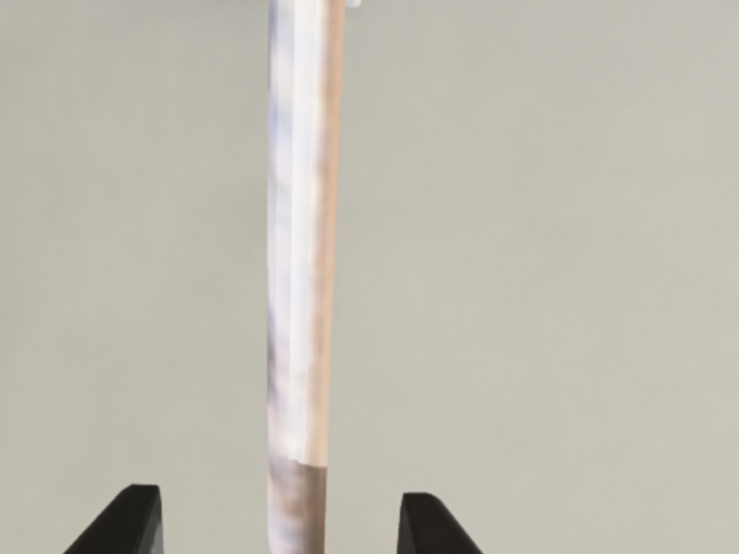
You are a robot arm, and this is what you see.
Q1. From where this photo was taken, how far away is the wooden skewer seen at [293, 71], in cm? Roughly is fine.
A1. Approximately 9 cm

Q2. camera to the point at [303, 277] distance pls
(Unit: cm) Roughly is fine.
A2. Approximately 9 cm

Q3. Need the closer of the point at [533, 38] and the point at [282, 248] to the camera.
A3. The point at [282, 248]

Q4. what is distance of the point at [256, 253] to the camera
(Unit: cm) Roughly is fine.
A4. Approximately 60 cm

Q5. What depth would a depth sensor at the camera report for the point at [508, 514], in cm? Roughly is fine.
A5. Approximately 63 cm

